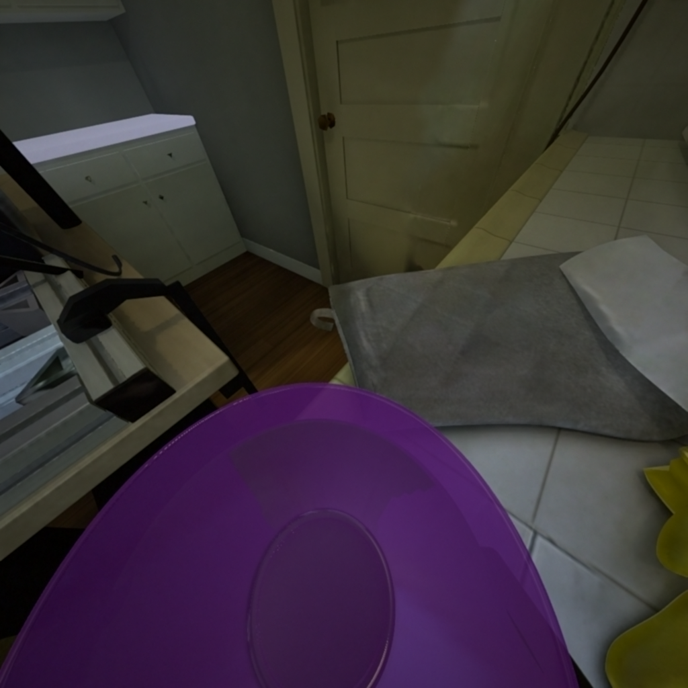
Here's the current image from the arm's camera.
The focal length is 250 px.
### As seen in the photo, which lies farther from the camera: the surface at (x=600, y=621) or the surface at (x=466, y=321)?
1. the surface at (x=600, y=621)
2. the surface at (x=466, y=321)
2

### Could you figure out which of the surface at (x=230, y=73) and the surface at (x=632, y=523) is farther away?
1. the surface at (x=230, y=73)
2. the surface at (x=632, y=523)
1

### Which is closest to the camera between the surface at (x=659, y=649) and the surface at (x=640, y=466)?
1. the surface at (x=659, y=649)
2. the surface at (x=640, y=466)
1

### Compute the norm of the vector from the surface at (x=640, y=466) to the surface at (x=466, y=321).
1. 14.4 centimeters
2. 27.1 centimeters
1

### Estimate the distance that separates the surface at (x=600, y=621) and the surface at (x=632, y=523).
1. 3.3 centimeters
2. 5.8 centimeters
2

